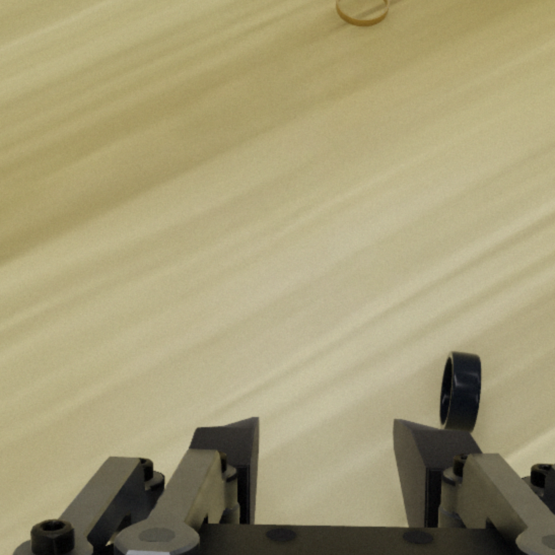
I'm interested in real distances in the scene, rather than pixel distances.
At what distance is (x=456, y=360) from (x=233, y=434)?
9.2 centimetres

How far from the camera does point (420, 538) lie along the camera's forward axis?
13.8cm

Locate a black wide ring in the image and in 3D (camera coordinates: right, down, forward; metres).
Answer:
(468,387), at (0.052, 0.030, 0.259)

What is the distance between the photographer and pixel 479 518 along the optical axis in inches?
5.90

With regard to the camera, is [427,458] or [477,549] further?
[427,458]

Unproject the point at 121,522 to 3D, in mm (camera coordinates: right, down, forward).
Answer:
(-25, 38, 148)

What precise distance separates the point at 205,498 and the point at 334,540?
0.021 meters

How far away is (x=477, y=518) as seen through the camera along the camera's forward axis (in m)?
0.151

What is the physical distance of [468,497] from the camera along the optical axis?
0.157 meters

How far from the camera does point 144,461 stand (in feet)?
0.538

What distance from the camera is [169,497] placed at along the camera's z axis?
0.136 m

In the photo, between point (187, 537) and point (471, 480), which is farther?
point (471, 480)

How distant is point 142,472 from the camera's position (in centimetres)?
15.5

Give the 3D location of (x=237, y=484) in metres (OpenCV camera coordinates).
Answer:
(-0.007, 0.038, 0.174)

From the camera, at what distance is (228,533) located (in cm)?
13.9

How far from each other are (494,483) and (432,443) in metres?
0.047

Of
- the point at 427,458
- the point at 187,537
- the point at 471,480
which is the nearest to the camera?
the point at 187,537

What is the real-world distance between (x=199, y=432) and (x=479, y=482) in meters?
0.067
